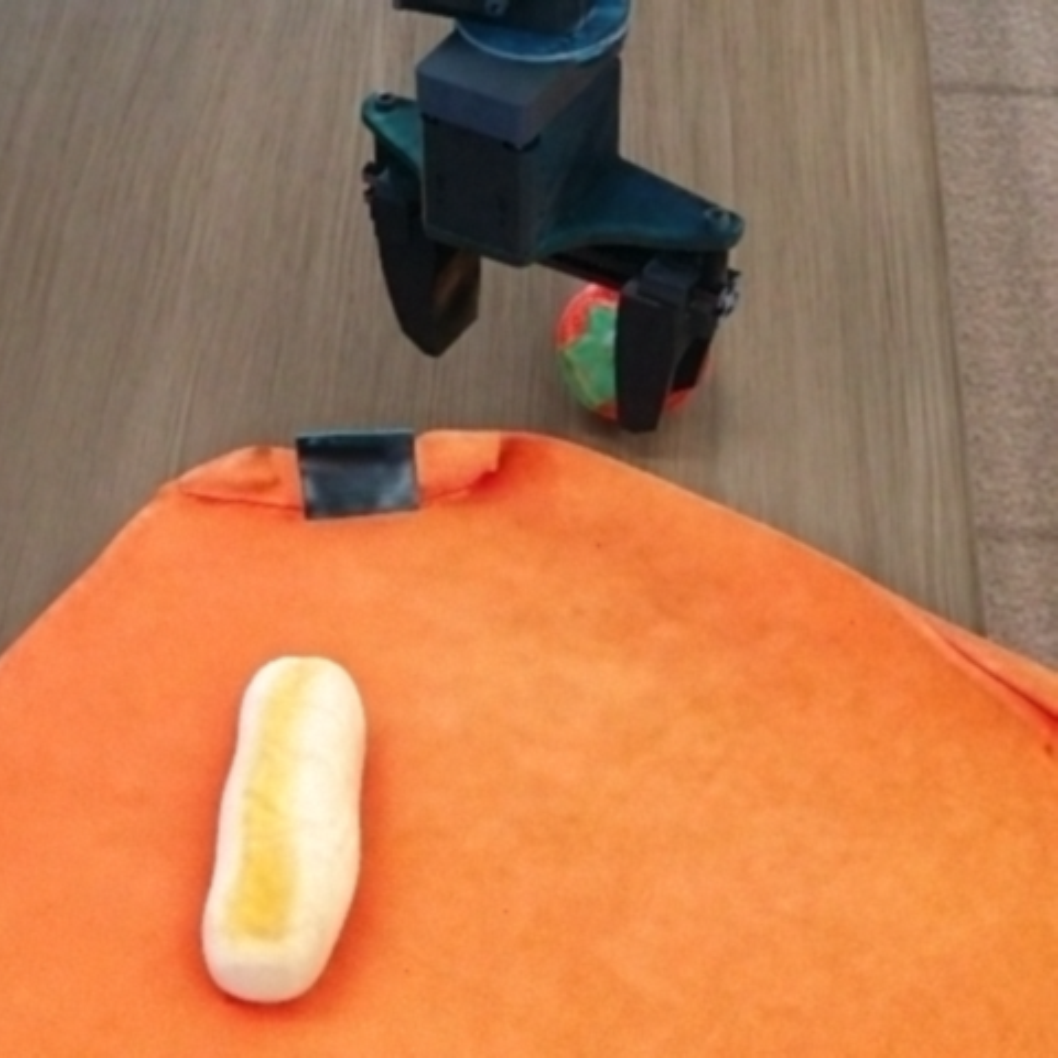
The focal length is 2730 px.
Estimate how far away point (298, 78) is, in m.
0.88
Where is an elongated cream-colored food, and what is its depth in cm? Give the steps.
Pixel: (292, 748)
Edge pixels: (218, 818), (359, 840)
Size in the image = √((359 − 218)² + (840 − 818)²) = 143 px
Actual size ≈ 3.4 cm
Depth = focal length × actual size ÷ size in the image = 2730 × 3.4 ÷ 143 = 64.9 cm
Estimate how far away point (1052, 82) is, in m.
2.15
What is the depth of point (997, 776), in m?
0.67
